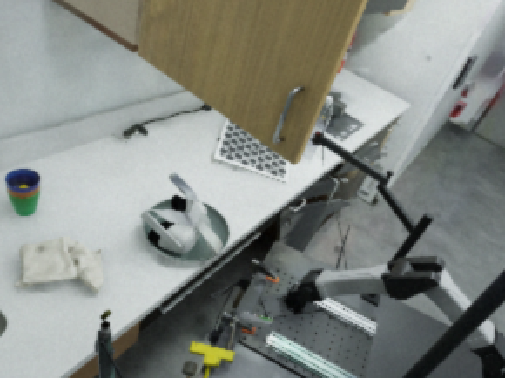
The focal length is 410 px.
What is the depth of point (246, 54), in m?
0.723
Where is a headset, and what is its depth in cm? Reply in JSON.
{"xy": [178, 239], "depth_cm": 108.6}
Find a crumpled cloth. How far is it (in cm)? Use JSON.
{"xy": [68, 267], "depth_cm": 96.5}
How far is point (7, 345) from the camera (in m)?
0.827
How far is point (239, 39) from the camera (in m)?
0.721
